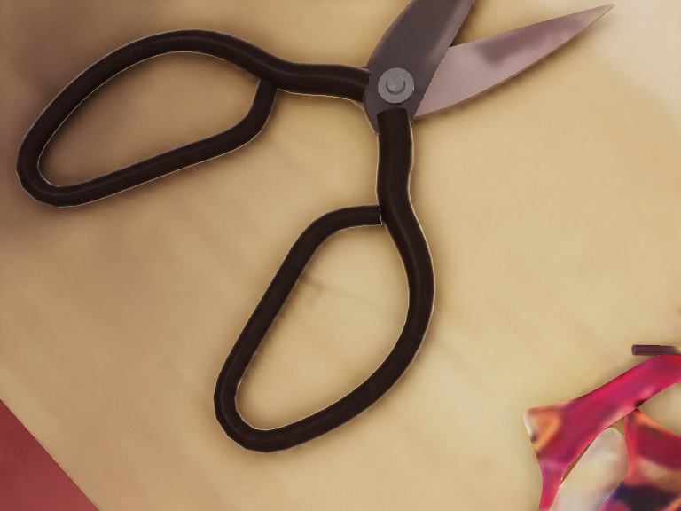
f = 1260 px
If I'm looking through this camera, how far away is the point at x=144, y=273? (Unit: centimetres) Format: JSON
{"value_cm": 31.3}

Work out how far the black scissors at x=443, y=82 is from the camera's viewpoint. (Unit: centimetres) Format: JSON
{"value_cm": 31.7}

How far off is the point at x=259, y=315 from whoever took this picture? (Unit: centimetres) Format: JSON
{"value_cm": 30.1}

What's the range from the camera to the point at x=240, y=66? (Unit: centimetres) Format: JSON
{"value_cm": 32.3}

At what distance from the camera does the point at x=379, y=58 appear? (Unit: centimetres) Format: JSON
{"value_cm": 31.7}

